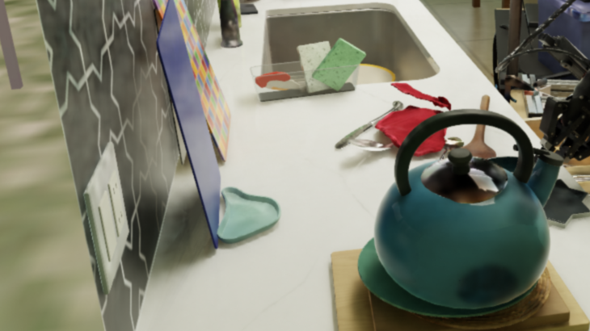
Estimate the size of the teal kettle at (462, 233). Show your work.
True span ~ 21.8 cm
Opposite edges: (448, 306), (487, 110)
Apparent span = sqrt((487 - 448)**2 + (306 - 110)**2) = 200 px
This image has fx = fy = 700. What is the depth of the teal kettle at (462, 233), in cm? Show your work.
Depth = focal length * true span / apparent span = 700 * 21.8 / 200 = 76.3 cm
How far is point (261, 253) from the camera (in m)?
0.966
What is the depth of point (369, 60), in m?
2.319
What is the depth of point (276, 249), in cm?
97.4
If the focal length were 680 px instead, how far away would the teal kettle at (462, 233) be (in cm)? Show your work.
Depth = focal length * true span / apparent span = 680 * 21.8 / 200 = 74.1 cm
